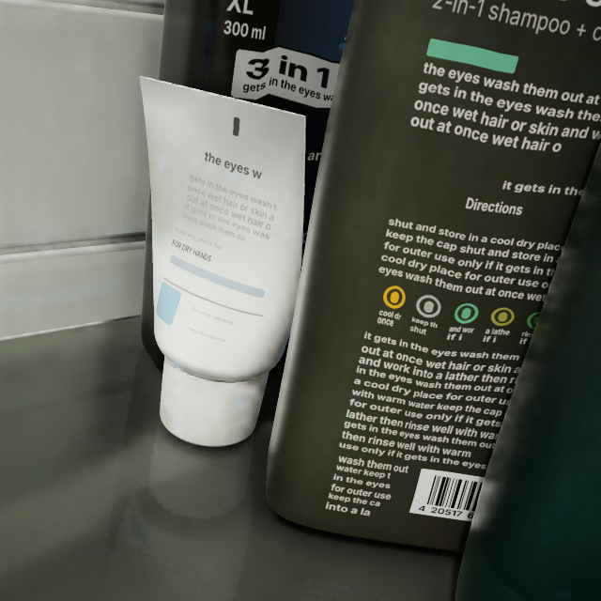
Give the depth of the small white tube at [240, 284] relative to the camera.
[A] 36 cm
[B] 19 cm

B

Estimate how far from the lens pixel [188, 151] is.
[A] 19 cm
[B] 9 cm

A

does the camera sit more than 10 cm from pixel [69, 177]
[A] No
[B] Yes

B

